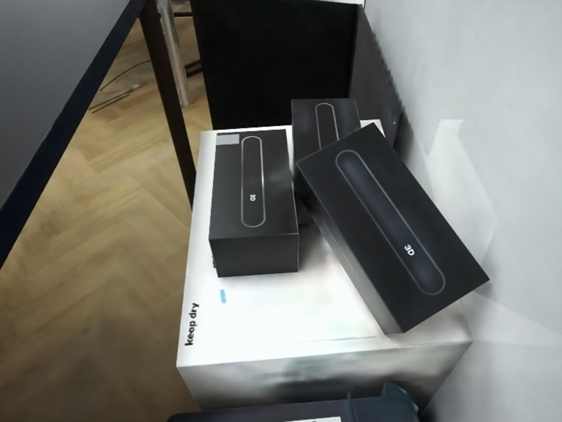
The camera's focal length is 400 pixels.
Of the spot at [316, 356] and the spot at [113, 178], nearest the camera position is the spot at [316, 356].
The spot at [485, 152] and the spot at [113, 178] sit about 1.339 m from each other.
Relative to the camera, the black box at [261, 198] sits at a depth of 0.479 m.
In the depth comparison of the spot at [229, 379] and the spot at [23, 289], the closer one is the spot at [229, 379].
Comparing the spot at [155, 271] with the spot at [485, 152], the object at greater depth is the spot at [155, 271].
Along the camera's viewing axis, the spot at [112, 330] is 1.039 m out.
